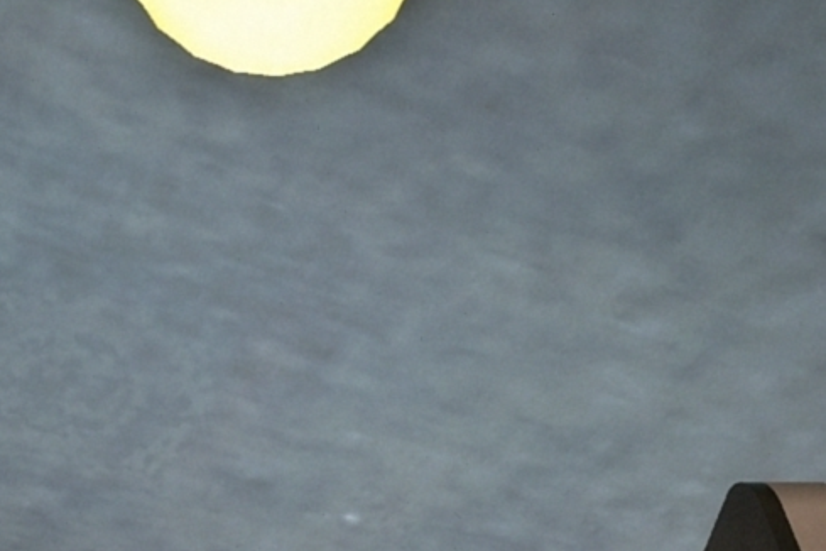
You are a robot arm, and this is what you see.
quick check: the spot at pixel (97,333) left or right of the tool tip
The spot at pixel (97,333)? left.
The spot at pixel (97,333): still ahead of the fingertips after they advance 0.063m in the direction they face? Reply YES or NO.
YES
